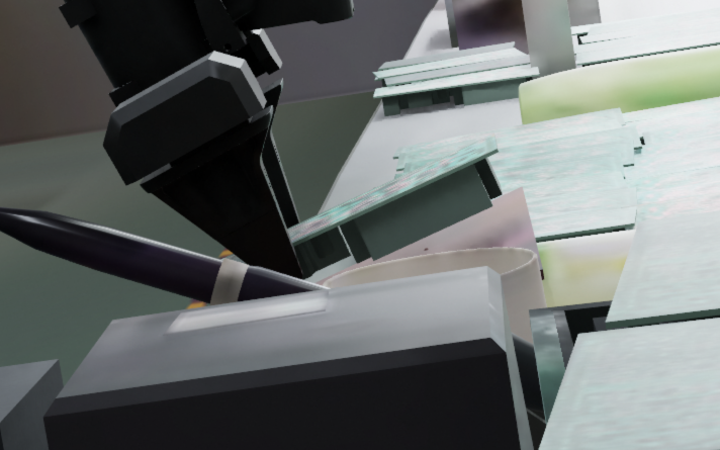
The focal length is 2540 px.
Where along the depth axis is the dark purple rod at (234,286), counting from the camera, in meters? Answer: 0.828 m
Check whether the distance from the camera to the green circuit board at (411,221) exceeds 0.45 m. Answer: yep
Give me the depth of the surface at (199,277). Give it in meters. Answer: 0.829 m
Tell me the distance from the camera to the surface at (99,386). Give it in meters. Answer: 0.703 m
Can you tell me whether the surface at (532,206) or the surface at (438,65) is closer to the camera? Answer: the surface at (532,206)
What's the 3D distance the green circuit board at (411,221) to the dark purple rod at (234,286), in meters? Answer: 0.229 m
